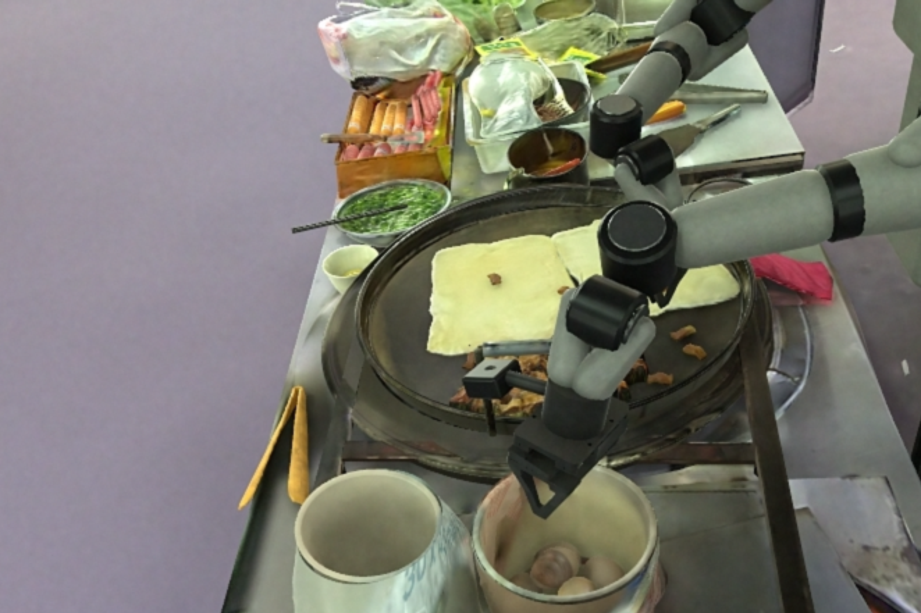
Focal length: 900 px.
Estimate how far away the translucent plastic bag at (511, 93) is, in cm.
177.7
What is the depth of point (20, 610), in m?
2.15
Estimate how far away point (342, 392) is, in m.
1.28
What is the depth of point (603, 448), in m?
0.81
